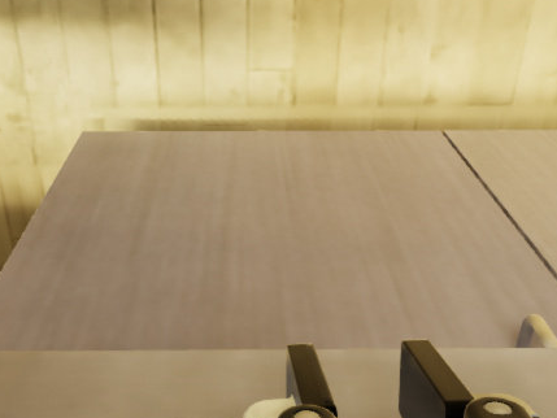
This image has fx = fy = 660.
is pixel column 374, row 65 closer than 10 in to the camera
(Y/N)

N

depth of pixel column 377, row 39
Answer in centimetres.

86.2 cm, roughly.

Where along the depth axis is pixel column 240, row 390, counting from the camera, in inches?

The camera is 8.9 in from pixel column 240, row 390.

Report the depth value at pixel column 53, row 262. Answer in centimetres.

The camera is 52.2 cm from pixel column 53, row 262.

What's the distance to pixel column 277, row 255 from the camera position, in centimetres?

Close to 54.3 cm.

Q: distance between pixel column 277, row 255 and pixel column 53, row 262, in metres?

Looks like 0.180 m.

